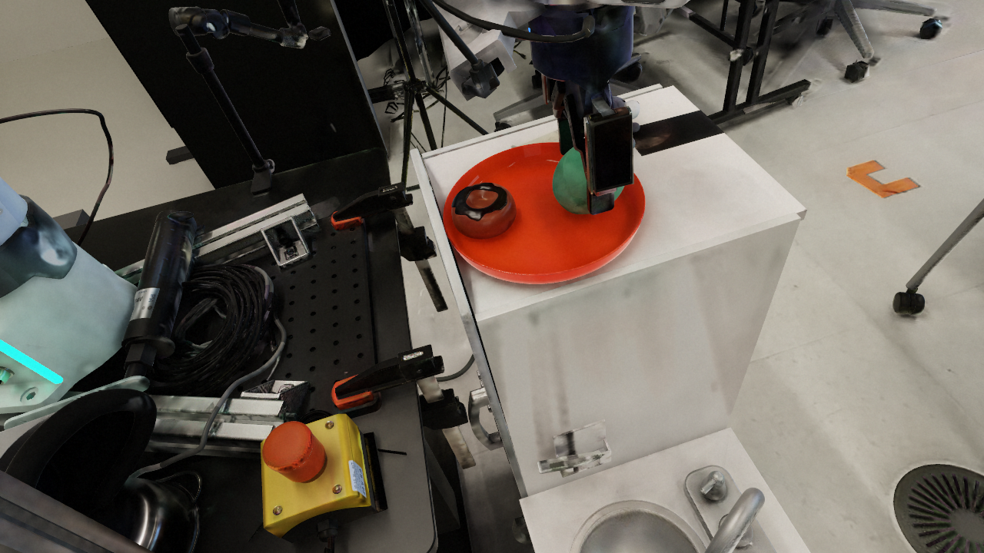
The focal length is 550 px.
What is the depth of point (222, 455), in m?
0.51
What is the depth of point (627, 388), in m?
0.59
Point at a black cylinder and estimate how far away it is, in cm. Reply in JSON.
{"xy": [137, 342], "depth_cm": 54.1}
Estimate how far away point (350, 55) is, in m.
1.78
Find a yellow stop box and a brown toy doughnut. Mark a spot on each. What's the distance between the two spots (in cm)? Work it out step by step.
Yellow stop box: at (307, 494), depth: about 42.3 cm
Brown toy doughnut: at (497, 204), depth: about 48.8 cm
Difference across the image: about 27.5 cm
Depth difference = 48.8 - 42.3 = 6.5 cm
Total distance = sqrt(difference across the image^2 + depth difference^2) = sqrt(27.5^2 + 6.5^2) = 28.3 cm
